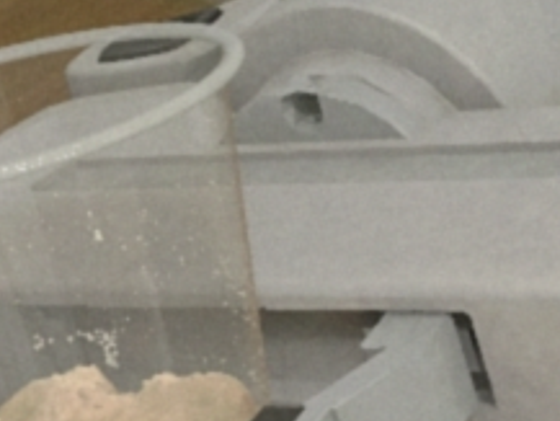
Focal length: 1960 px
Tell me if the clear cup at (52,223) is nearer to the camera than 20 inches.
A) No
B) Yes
B
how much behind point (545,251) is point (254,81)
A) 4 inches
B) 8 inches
A
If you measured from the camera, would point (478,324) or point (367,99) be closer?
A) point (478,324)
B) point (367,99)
A
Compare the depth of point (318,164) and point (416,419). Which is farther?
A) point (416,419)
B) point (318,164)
B
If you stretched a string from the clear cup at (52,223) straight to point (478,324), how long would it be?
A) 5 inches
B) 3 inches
B
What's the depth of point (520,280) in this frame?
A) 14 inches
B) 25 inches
A
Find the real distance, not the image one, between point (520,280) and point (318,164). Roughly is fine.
4 inches
